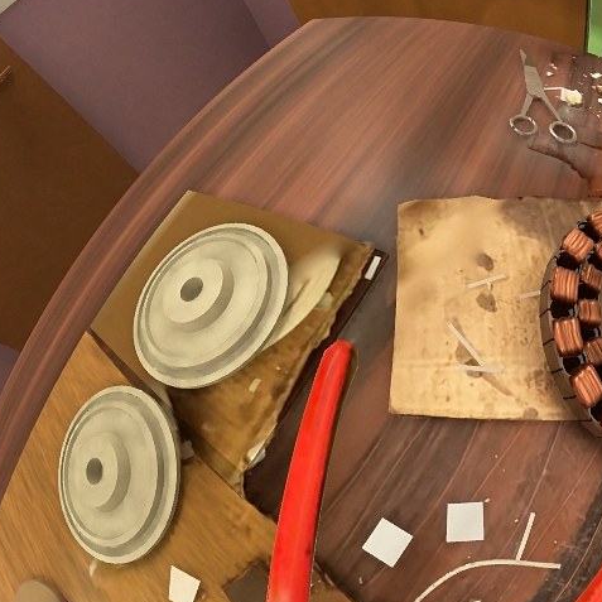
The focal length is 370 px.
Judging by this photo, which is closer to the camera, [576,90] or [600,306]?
[600,306]

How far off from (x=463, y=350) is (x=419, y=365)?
0.027m

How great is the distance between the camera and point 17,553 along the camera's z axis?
0.729ft

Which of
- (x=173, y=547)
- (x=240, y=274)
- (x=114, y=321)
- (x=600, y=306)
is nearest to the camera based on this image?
(x=600, y=306)

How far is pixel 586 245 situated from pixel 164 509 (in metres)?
0.287

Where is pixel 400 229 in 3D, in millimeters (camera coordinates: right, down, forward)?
(68, -51, 244)

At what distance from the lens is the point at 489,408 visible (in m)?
0.172

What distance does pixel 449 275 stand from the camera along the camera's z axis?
216 millimetres

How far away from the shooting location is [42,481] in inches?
9.80

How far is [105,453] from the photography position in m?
0.213

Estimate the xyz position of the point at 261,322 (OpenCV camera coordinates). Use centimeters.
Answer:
(-2.5, 1.4, 23.7)

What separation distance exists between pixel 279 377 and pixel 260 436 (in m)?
0.037

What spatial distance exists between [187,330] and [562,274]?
0.757 feet

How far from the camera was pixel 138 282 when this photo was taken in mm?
312

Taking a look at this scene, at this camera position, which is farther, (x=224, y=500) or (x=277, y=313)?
(x=277, y=313)

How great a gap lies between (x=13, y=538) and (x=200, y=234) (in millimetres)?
359

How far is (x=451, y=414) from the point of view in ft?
0.583

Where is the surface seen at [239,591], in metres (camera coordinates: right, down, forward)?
(-0.033, 0.158, 0.155)

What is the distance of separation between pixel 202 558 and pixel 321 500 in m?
0.141

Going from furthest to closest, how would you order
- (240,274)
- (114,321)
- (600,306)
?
(114,321) → (240,274) → (600,306)

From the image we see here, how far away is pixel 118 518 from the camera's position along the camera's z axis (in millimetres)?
196

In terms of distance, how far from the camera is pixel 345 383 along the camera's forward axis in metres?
0.110
